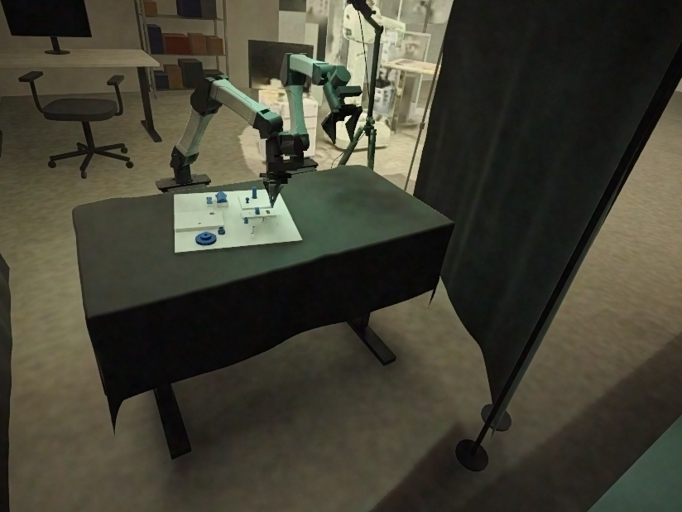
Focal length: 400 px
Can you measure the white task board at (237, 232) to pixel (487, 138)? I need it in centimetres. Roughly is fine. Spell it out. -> one hundred thirty-five centimetres
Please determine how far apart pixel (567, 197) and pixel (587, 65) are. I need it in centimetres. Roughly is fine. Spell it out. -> forty-one centimetres
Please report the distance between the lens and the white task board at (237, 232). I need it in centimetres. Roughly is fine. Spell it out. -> one hundred twenty-seven centimetres
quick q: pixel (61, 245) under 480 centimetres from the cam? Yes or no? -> yes
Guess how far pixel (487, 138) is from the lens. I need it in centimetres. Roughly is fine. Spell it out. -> one hundred ninety-seven centimetres
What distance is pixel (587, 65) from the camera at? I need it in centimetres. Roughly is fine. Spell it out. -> one hundred twenty-five centimetres
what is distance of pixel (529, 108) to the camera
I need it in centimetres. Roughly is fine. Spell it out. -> one hundred fifty-eight centimetres
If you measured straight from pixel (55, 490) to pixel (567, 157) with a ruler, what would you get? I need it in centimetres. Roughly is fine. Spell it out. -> one hundred ninety-eight centimetres
